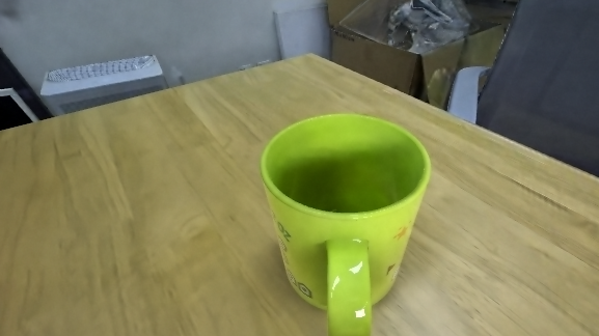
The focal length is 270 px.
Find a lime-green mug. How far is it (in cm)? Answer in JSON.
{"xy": [346, 193], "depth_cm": 21.1}
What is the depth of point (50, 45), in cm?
96.9
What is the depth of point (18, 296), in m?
0.182
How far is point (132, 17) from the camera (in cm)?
105.8
